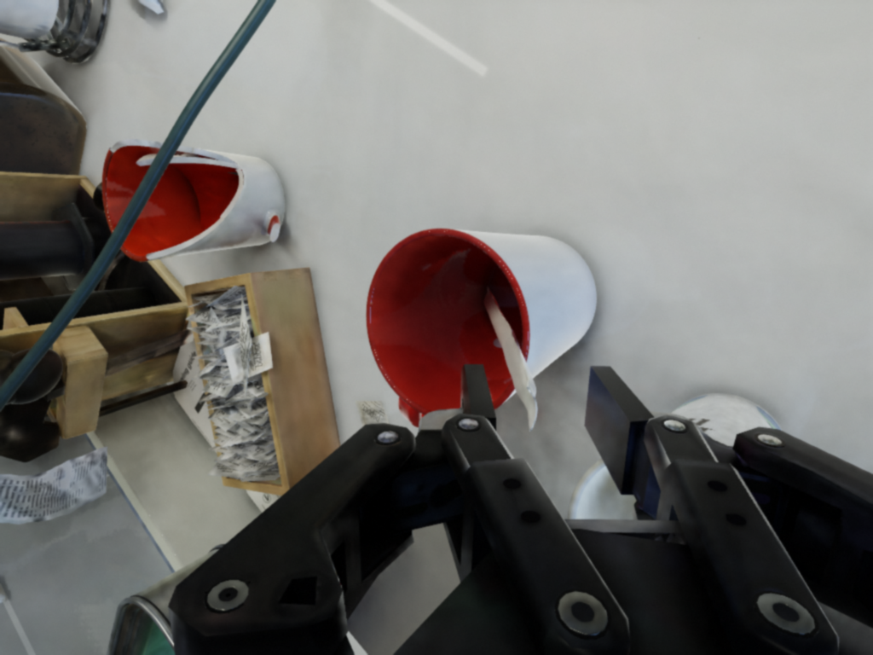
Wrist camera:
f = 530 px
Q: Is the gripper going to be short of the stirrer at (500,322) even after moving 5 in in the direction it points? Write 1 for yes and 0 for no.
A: 0
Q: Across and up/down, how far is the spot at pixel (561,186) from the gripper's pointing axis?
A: right 1.8 in; up 2.2 in
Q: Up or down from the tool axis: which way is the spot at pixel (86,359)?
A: down
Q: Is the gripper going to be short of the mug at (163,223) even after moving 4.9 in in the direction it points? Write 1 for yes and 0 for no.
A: 1
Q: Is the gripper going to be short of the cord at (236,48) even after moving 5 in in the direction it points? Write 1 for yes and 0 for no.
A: 1
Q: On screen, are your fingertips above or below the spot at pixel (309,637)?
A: above
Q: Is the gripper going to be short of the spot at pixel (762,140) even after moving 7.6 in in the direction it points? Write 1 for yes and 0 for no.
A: 0
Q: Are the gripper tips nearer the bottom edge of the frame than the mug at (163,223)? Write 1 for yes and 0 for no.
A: 1
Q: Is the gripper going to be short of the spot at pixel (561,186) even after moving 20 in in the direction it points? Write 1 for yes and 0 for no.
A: 0
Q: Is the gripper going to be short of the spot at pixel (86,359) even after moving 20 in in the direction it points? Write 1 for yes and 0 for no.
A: 0
